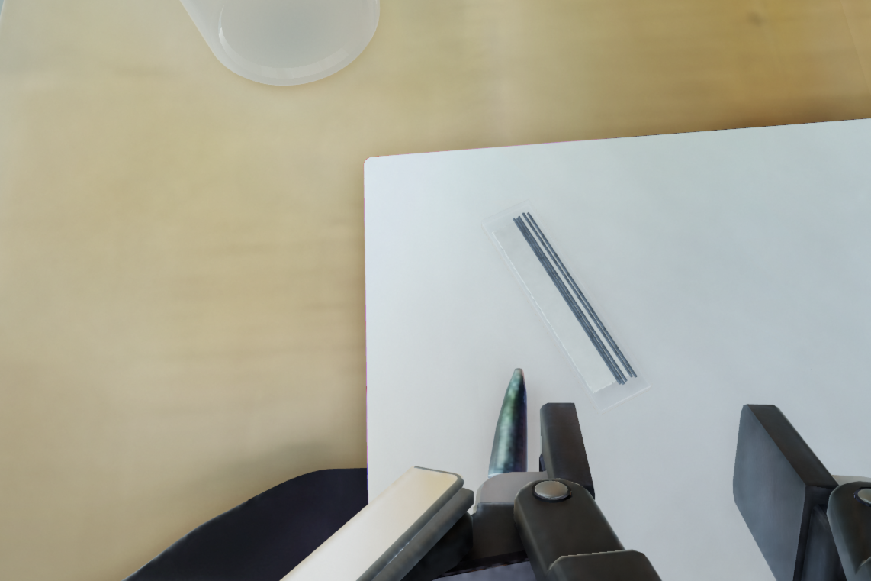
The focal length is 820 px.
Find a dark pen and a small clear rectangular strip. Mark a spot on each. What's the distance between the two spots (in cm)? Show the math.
Dark pen: at (507, 440), depth ~ 20.4 cm
Small clear rectangular strip: at (582, 325), depth ~ 22.3 cm
Difference across the image ~ 3.5 cm
Depth difference = 22.3 - 20.4 = 1.9 cm
Total distance = sqrt(difference across the image**2 + depth difference**2) = sqrt(3.5**2 + 1.9**2) = 4.0 cm
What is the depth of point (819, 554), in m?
0.125
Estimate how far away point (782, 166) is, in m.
0.249
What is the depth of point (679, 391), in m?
0.218
